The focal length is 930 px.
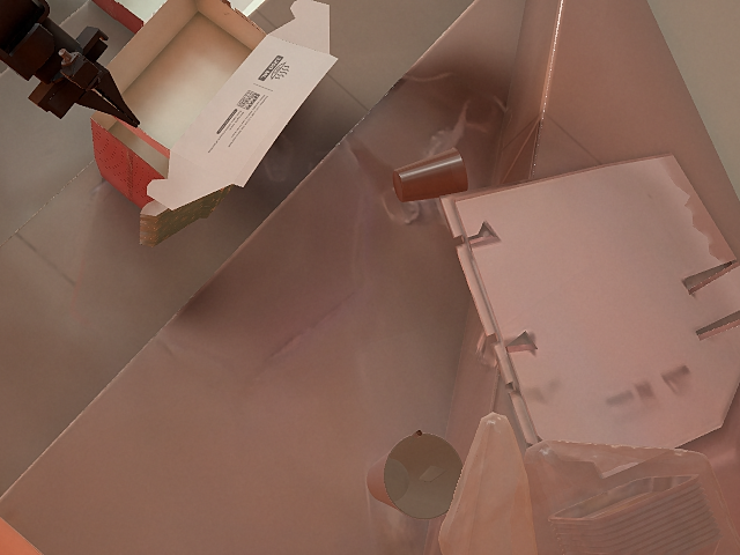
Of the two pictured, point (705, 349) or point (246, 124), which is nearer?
point (246, 124)

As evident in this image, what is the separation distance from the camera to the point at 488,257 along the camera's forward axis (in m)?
1.057

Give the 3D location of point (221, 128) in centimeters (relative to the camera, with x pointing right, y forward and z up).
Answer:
(-16.3, 101.6, 16.3)

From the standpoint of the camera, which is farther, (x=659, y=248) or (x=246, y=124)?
(x=659, y=248)

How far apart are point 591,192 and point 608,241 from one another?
0.204 ft

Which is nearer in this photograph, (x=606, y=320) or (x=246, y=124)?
(x=246, y=124)

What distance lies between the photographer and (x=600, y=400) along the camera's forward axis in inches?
41.30

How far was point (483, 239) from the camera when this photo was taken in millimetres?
1066

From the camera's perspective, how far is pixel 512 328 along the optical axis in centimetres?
104.4

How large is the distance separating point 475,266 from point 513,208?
0.278ft

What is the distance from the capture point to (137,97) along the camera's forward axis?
3.649 feet

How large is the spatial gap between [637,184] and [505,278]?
218 millimetres

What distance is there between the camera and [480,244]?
1059 mm

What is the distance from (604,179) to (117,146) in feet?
1.936

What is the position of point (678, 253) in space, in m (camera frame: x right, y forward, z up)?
(0.372, 1.119, 0.029)

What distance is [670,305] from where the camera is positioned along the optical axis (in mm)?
1099

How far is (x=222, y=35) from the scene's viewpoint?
1.137 m
